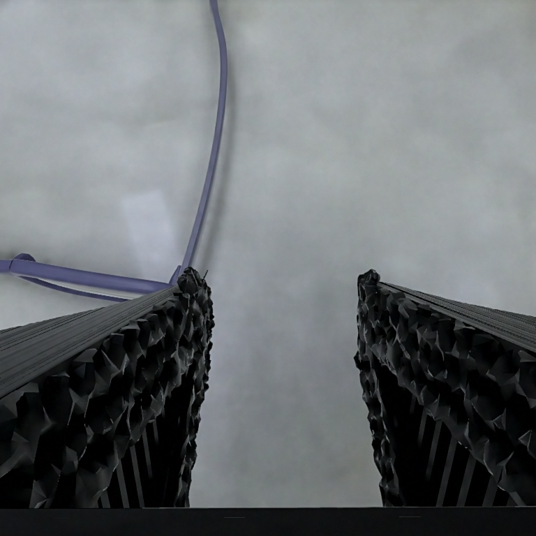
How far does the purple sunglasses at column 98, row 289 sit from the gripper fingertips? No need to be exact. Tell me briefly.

The purple sunglasses at column 98, row 289 is 4 in away.

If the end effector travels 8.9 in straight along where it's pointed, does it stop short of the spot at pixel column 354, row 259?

Nope

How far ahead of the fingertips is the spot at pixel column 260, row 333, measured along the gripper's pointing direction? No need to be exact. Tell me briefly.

Close to 3 in.

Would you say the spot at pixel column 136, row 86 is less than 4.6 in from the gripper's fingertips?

Nope

